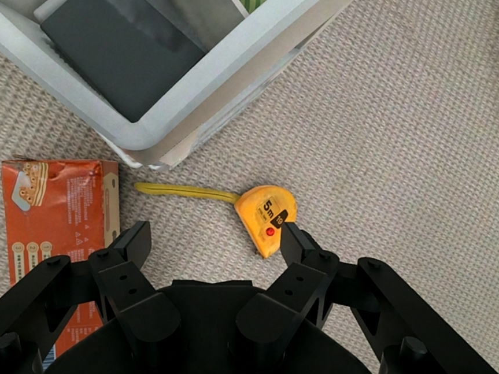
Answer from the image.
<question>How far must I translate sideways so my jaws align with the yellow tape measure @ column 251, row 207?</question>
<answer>Right: 3.9 centimeters</answer>
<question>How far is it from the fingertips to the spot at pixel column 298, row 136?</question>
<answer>About 20.4 centimeters</answer>
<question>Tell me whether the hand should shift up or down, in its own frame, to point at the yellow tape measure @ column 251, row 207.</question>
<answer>Down</answer>
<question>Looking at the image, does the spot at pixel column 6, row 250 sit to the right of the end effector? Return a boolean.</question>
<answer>False</answer>
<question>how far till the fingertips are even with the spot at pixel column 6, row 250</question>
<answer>About 8.3 centimeters</answer>
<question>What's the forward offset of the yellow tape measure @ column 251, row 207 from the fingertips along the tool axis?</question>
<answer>About 10.4 centimeters</answer>
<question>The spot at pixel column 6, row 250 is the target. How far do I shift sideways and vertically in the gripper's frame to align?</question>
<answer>Left: 23.6 centimeters, down: 6.4 centimeters</answer>
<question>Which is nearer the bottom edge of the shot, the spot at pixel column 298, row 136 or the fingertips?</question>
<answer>The fingertips</answer>
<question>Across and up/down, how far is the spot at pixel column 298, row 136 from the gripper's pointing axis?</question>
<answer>Right: 10.6 centimeters, up: 5.8 centimeters</answer>
